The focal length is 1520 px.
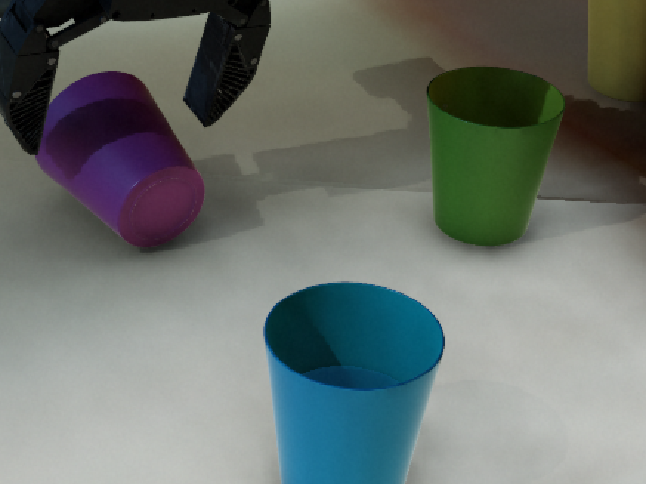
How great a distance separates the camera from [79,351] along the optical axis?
745 millimetres

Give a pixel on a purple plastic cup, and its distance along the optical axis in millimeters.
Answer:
(138, 156), 801 millimeters

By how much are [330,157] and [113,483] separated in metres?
0.319

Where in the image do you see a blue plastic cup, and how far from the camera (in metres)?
(345,427), 0.613 metres

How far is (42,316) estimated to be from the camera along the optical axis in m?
0.768

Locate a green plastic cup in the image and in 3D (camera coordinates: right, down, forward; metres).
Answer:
(501, 123), at (0.102, -0.068, 0.871)

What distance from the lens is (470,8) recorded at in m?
1.138

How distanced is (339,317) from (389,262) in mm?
166

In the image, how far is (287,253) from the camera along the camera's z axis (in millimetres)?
832

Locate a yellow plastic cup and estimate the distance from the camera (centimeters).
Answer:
(626, 6), 97.2 centimeters

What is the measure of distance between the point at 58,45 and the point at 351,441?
268mm

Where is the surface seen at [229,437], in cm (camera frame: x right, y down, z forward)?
(-4.2, 8.8, 69.7)

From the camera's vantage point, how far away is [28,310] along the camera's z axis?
77.2 centimetres

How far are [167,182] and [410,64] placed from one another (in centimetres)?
29.6

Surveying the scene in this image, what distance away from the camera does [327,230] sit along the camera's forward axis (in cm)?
85.5

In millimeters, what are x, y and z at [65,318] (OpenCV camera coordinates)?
(-129, 39, 768)

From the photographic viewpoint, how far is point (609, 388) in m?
0.746

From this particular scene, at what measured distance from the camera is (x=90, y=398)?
2.344 feet
